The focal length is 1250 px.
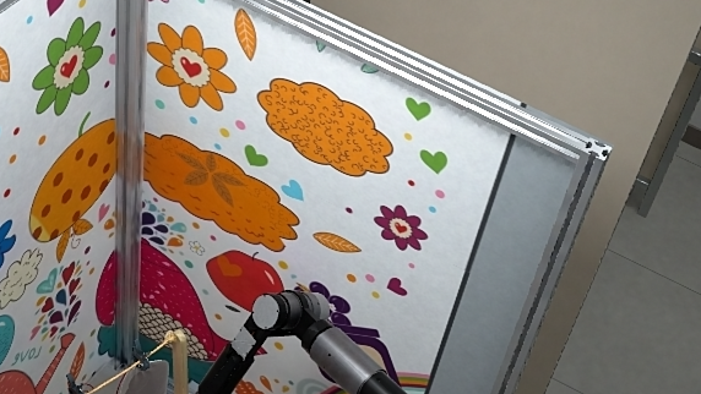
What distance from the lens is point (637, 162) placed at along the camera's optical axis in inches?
101.30

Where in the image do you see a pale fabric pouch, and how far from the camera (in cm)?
(141, 382), 214.7 cm

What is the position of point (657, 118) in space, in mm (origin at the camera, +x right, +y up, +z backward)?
(621, 160, -2481)

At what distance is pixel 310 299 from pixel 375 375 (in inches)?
8.00

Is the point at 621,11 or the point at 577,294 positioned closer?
the point at 621,11

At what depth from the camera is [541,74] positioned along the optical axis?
2.562m

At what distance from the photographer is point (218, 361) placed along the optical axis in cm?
207.1

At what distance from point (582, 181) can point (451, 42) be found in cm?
92.7

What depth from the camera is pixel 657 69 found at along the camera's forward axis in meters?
2.411

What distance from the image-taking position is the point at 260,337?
204.1 cm

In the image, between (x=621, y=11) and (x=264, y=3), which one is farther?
(x=621, y=11)

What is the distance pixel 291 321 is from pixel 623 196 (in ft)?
3.053

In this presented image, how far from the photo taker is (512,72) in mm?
2597

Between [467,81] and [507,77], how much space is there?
84.5cm

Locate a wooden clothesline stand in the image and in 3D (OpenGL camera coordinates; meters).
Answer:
(181, 389), at (-0.296, -0.341, -2.247)

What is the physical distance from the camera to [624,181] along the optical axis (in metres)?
2.622

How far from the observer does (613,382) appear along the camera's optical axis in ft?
12.231

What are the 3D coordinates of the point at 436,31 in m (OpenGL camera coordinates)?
(0.183, 0.352, -2.632)
